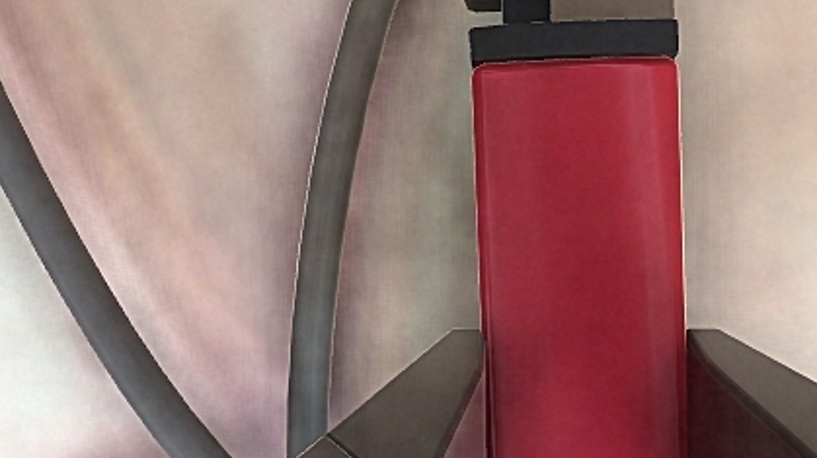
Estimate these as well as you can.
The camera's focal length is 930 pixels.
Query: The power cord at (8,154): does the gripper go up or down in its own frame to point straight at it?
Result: up
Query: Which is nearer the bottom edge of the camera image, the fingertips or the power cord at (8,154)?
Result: the fingertips
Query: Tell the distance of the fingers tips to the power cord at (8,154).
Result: about 7.3 centimetres
